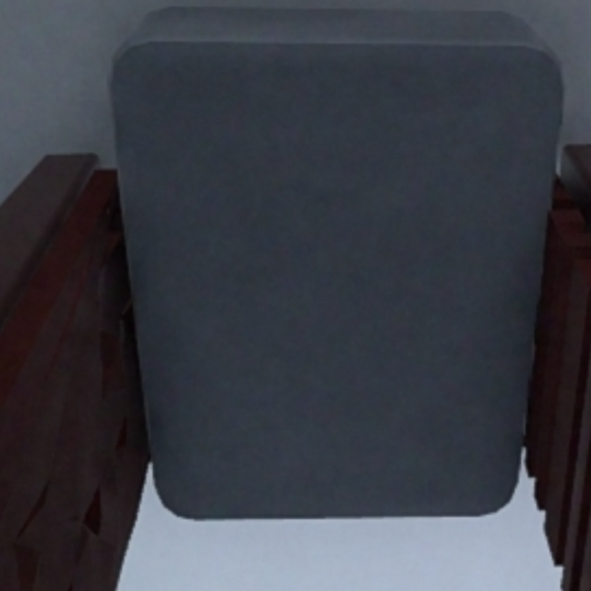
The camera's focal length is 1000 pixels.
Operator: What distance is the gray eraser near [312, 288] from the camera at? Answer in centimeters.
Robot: 6.8
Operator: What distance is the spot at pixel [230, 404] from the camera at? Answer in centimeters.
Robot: 7.2
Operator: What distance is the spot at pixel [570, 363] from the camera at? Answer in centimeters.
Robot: 5.9
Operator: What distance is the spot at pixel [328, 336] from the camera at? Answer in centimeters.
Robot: 7.0
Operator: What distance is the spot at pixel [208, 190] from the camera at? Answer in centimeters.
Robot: 6.6
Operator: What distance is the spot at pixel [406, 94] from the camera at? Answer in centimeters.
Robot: 6.3
